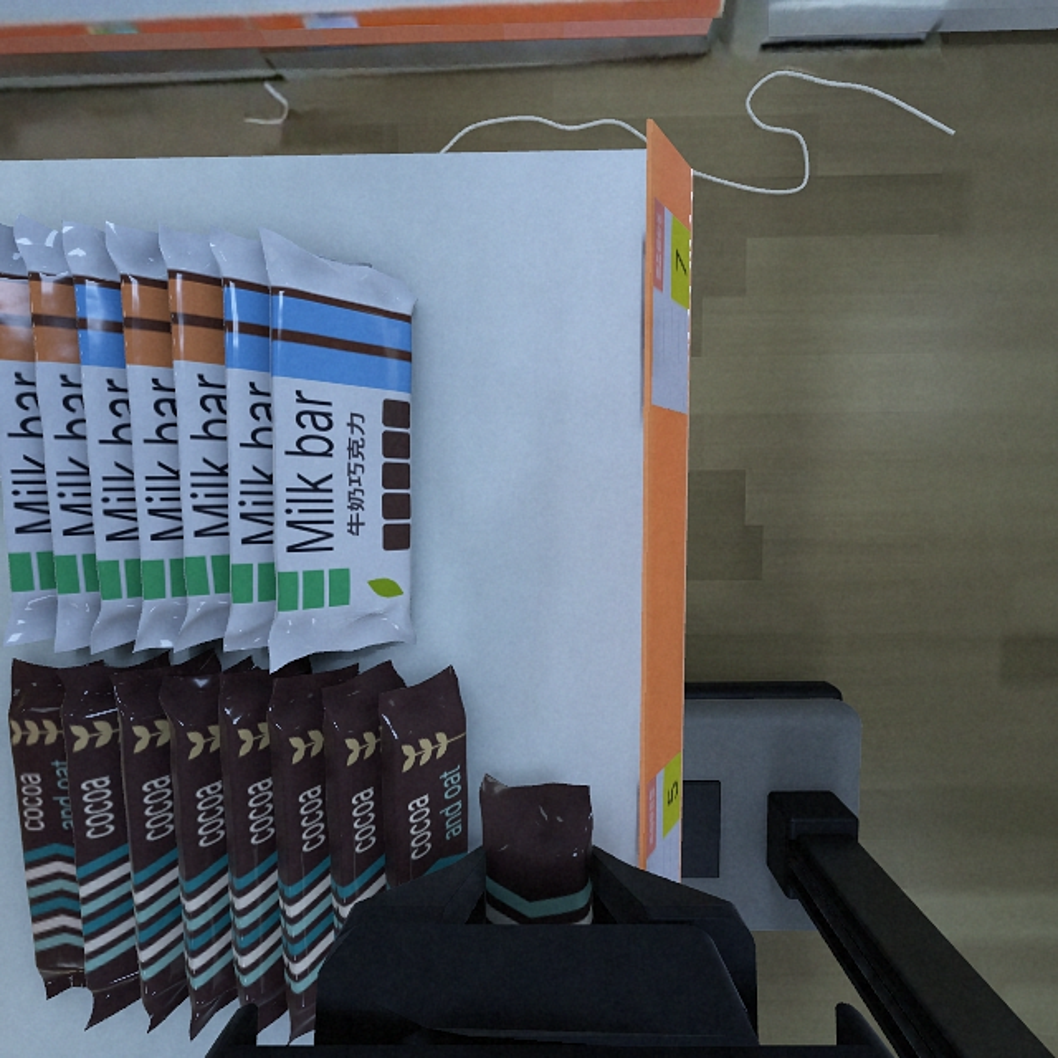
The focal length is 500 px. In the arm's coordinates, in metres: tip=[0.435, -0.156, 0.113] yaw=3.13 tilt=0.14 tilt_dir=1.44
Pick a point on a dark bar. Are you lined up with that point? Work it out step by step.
Dark bar: pixel (309, 916)
Where the gripper would land: (537, 777)
Offset right in the picture ≈ -0.089 m
Offset up in the picture ≈ -0.041 m
Picture right, in the arm's axes = (cos(yaw), sin(yaw)) = (cos(3.13), sin(3.13)) = (-1.000, 0.012)
Picture up, in the arm's axes = (-sin(yaw), cos(yaw)) = (-0.012, -1.000)
Move = offset right × picture right + offset up × picture up = -0.089 × (-1.000, 0.012) + (-0.041) × (-0.012, -1.000) = (0.089, 0.040) m
Target = tip + move = (0.435, -0.156) + (0.089, 0.040) = (0.524, -0.116) m
Length of the move = √(0.089² + 0.040²) = 0.098 m
Lined up (within 0.02 m)? 0.098 ≥ 0.02, so no
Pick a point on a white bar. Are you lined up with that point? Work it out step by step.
White bar: pixel (352, 344)
Where the gripper would land: (537, 777)
Offset right in the picture ≈ -0.068 m
Offset up in the picture ≈ 0.178 m
Picture right, in the arm's axes = (cos(yaw), sin(yaw)) = (cos(3.13), sin(3.13)) = (-1.000, 0.012)
Picture up, in the arm's axes = (-sin(yaw), cos(yaw)) = (-0.012, -1.000)
Move = offset right × picture right + offset up × picture up = -0.068 × (-1.000, 0.012) + 0.178 × (-0.012, -1.000) = (0.066, -0.179) m
Target = tip + move = (0.435, -0.156) + (0.066, -0.179) = (0.501, -0.335) m
Length of the move = √(0.066² + (-0.179)²) = 0.191 m
Lined up (within 0.02 m)? 0.191 ≥ 0.02, so no
